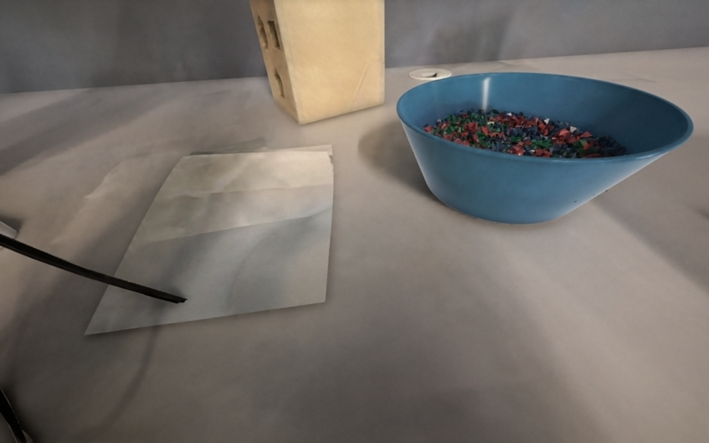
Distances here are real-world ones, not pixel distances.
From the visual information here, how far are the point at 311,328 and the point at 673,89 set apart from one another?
57.3 centimetres

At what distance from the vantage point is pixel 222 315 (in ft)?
0.500

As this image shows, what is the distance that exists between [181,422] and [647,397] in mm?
198

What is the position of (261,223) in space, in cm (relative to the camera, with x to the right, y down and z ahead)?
(-7.4, 0.2, 21.2)

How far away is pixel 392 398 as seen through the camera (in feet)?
0.384

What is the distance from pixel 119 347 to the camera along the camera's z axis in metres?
0.145

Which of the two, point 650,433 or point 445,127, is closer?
point 650,433

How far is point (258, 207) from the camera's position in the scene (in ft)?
0.751

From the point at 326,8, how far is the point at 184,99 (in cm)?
36.8

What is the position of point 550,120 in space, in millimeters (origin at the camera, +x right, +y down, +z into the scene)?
(176, -90, 239)

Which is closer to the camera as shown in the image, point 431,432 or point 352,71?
point 431,432

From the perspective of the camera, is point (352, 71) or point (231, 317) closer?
point (231, 317)

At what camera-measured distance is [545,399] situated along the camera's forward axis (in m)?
0.113

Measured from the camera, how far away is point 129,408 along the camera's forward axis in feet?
0.400

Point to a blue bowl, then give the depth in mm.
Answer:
(631,114), 192 mm

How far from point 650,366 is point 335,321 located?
0.145 m

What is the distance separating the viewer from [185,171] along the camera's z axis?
0.278 metres

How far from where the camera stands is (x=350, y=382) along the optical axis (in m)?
0.123

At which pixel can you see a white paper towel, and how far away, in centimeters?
(261, 246), 19.3 centimeters
